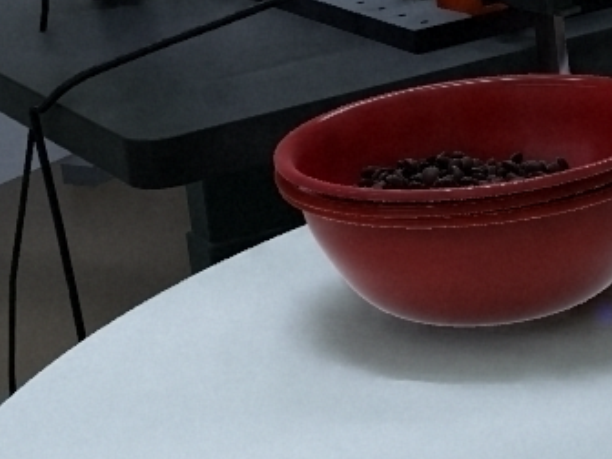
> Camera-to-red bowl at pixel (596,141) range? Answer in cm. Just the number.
100.0
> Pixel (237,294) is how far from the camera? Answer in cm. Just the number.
100.7
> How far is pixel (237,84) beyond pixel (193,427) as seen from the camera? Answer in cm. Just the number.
33.6
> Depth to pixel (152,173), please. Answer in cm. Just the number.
113.0
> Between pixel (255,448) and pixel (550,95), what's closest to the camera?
pixel (255,448)
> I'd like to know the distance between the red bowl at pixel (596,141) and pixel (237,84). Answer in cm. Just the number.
26.1
